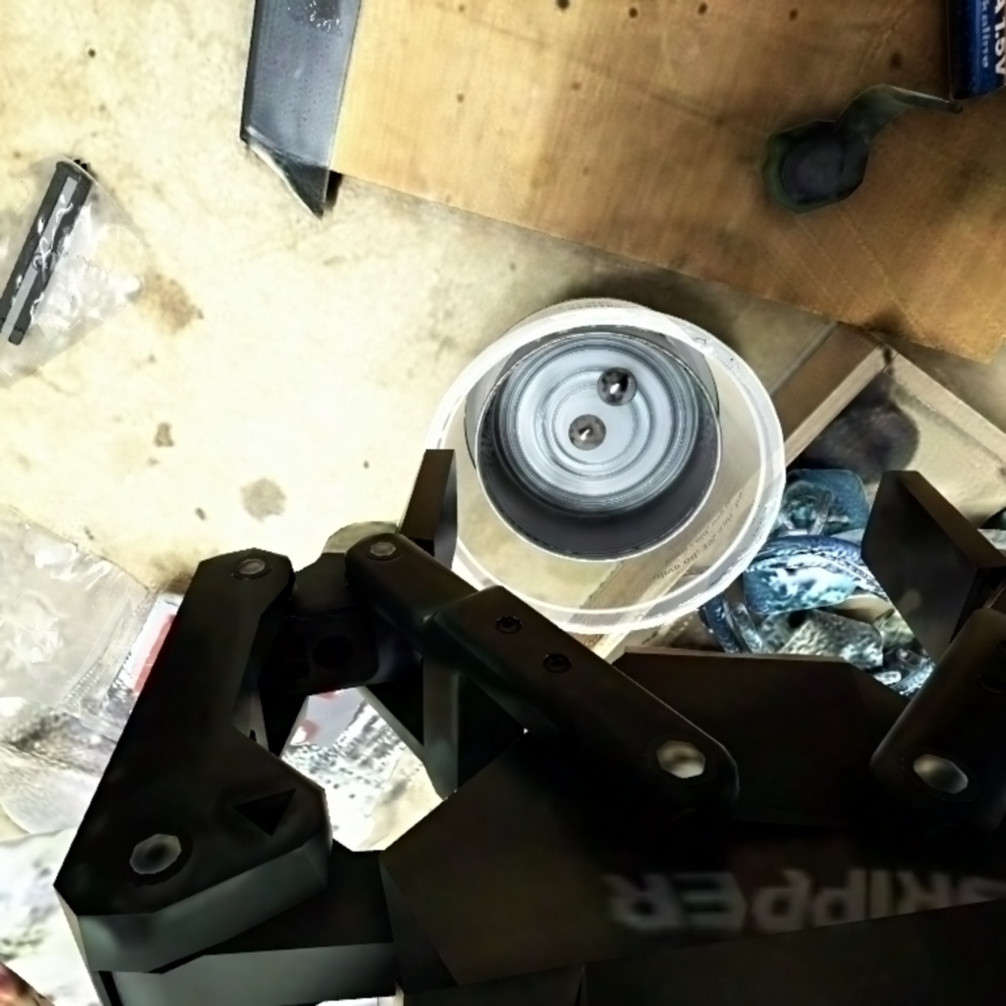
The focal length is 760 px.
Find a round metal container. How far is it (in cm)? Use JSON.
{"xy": [541, 504], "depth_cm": 31.0}
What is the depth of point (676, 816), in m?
0.071
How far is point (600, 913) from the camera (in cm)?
6.9
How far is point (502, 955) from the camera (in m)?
0.065
